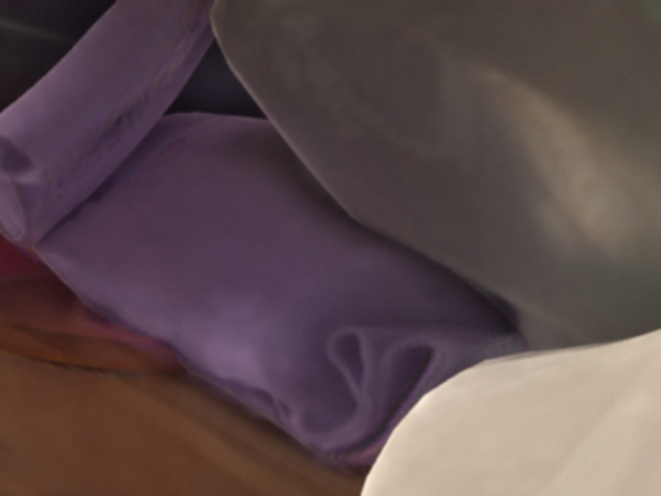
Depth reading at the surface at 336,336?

It's about 294mm away.

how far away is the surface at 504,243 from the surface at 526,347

I get 21mm.

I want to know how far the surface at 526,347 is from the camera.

It's roughly 306mm from the lens.

